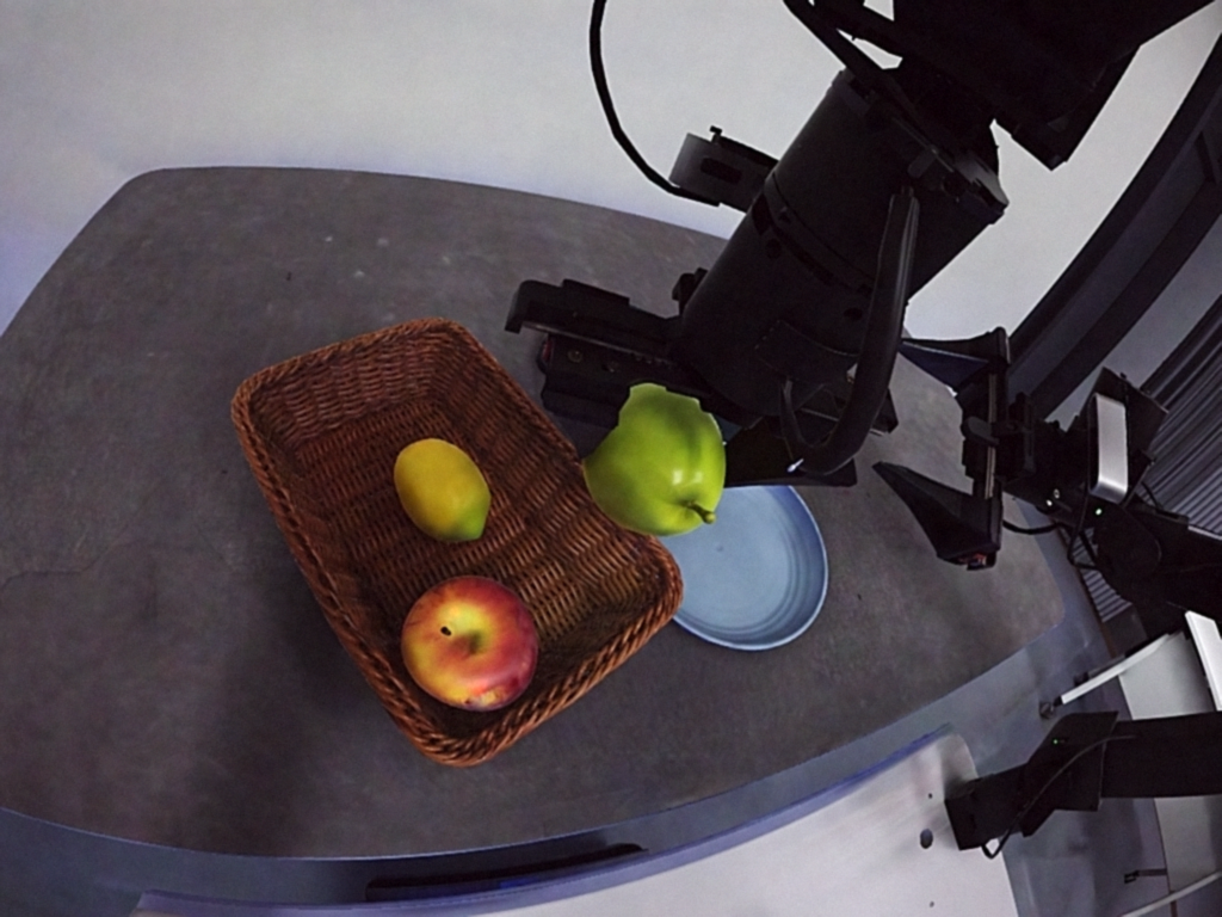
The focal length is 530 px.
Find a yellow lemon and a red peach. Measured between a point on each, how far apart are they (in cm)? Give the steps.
Yellow lemon: pixel (430, 480), depth ≈ 30.8 cm
Red peach: pixel (446, 639), depth ≈ 24.8 cm
Offset in the image plane ≈ 8.2 cm
Depth offset = 30.8 − 24.8 = 6.0 cm
Total distance = √(offset in the image plane² + depth offset²) = √(8.2² + 6.0²) = 10.2 cm
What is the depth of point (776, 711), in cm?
36.3
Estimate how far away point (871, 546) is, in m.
0.514
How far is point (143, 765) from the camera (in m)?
0.188
